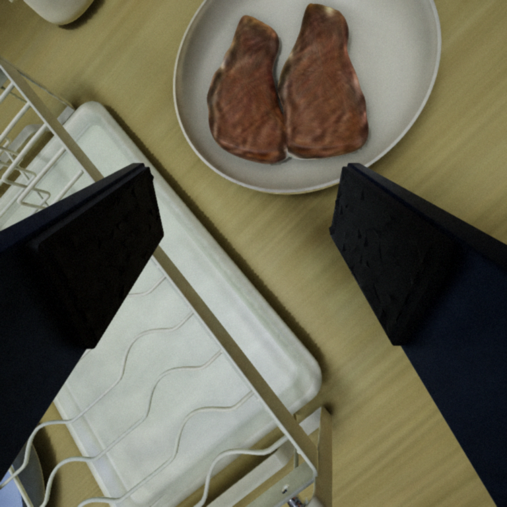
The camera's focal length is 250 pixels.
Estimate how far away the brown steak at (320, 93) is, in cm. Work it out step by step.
Physical size ≈ 13.6 cm
Edges: (307, 6), (331, 157)
Apparent size = sqrt((331 - 307)^2 + (157 - 6)^2) = 153 px
Depth = focal length * physical size / apparent size = 250 * 13.6 / 153 = 22.2 cm
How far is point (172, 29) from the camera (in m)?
0.269
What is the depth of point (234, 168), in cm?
22.9
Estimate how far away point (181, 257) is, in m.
0.243
